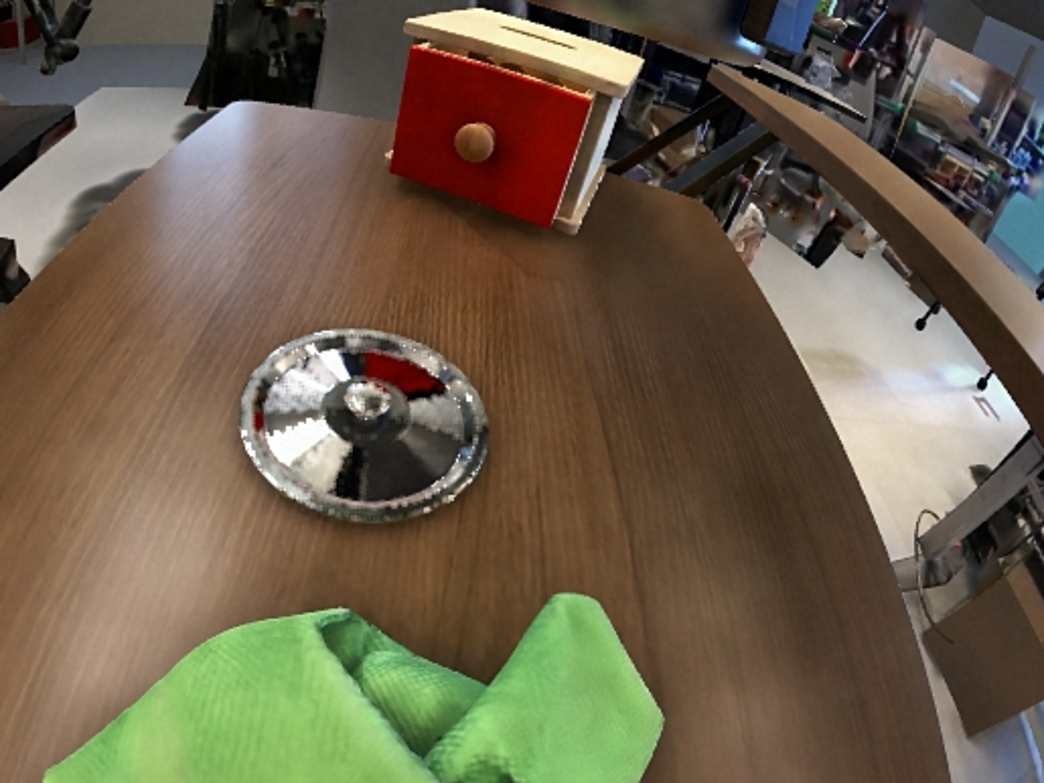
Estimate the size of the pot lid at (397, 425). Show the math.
Actual size ≈ 9.6 cm
Opposite edges: (239, 425), (488, 425)
Apparent size = 488 − 239 = 249 px
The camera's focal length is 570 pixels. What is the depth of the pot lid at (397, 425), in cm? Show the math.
Depth = focal length × actual size / apparent size = 570 × 9.6 / 249 = 22.0 cm
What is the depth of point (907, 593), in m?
0.983
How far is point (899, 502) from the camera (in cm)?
121.2
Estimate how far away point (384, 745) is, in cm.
9.8
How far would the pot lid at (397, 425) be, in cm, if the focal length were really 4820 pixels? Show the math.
Depth = focal length × actual size / apparent size = 4820 × 9.6 / 249 = 185.8 cm
